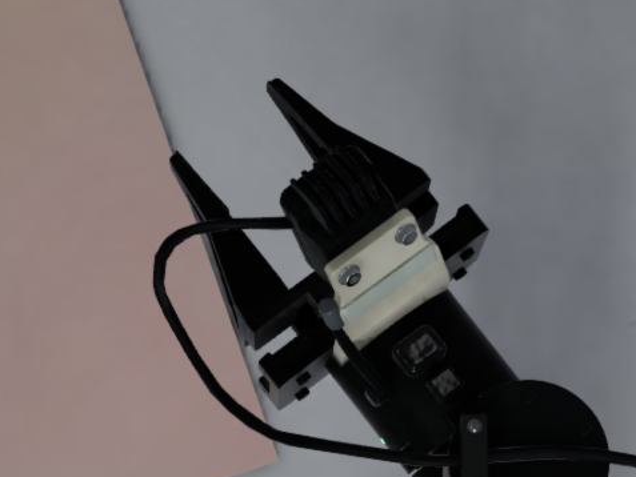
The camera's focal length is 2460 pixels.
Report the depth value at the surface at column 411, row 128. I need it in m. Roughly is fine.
1.3 meters
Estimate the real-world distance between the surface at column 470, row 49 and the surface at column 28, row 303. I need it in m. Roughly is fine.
0.3 meters
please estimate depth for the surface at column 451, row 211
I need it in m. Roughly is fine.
1.3 meters
